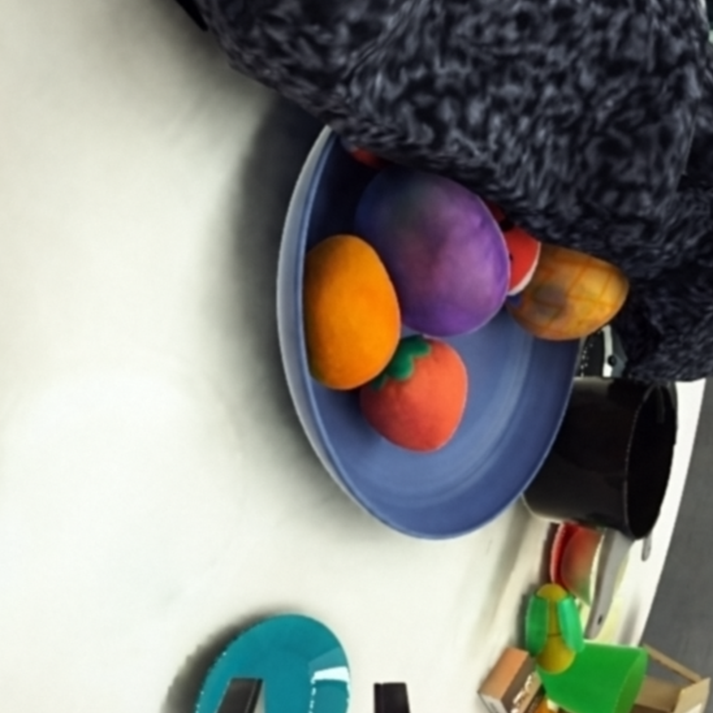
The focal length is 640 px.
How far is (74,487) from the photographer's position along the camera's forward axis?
213 millimetres

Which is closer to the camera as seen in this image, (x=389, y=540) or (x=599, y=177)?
(x=599, y=177)

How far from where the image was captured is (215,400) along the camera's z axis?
0.255 m

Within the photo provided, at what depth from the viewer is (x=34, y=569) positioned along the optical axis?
202 mm

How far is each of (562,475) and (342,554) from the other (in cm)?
16.6

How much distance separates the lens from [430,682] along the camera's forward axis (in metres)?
0.380

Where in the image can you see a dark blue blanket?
(495, 56)

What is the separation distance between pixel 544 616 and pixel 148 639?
0.313 meters

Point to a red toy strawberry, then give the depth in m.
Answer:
(418, 393), 0.267 m

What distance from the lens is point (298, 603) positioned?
29.5cm

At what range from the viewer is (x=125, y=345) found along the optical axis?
0.225m

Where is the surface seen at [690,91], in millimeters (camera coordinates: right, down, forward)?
(145, -110, 231)

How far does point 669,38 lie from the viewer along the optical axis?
0.222 meters

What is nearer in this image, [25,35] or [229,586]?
[25,35]

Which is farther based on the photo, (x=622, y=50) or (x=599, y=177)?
(x=599, y=177)

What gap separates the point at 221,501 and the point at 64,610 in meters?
0.080

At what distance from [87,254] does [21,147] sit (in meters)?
0.045

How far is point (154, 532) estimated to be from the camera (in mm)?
238

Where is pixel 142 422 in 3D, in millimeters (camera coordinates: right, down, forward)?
(-80, 26, 232)
